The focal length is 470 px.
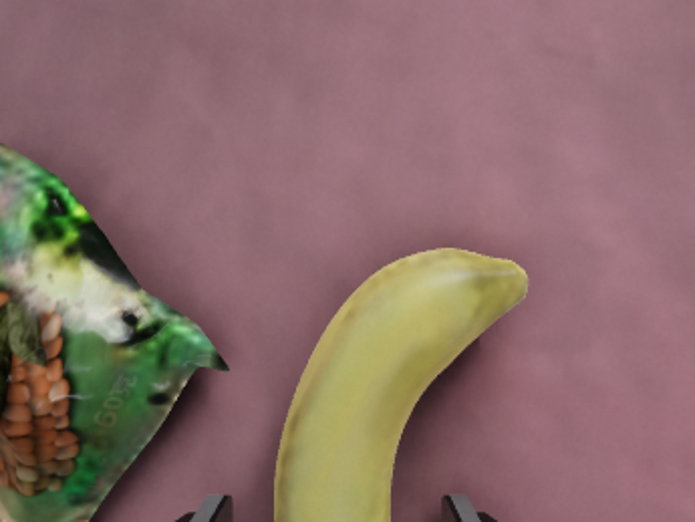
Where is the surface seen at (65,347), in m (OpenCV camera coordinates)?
(-0.086, 0.027, 0.144)

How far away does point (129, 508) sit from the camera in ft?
0.573

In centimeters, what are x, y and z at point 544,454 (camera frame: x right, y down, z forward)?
(6.0, 5.9, 14.4)

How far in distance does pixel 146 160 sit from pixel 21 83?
66 mm

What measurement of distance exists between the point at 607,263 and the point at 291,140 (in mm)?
109

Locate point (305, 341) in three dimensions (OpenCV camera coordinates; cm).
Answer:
(-1.4, 2.8, 16.1)

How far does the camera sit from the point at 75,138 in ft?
0.603

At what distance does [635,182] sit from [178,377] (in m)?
0.155

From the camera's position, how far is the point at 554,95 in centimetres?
14.6

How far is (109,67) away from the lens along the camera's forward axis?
181mm

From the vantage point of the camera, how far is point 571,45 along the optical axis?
145mm

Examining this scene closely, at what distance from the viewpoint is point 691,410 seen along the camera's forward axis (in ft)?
0.444

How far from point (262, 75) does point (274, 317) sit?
0.279 feet

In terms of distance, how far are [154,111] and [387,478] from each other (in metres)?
0.150

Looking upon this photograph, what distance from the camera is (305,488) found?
12.4 cm

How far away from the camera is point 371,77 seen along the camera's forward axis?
0.159 m

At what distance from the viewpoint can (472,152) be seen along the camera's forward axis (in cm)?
15.1

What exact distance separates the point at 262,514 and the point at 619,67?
0.184 meters
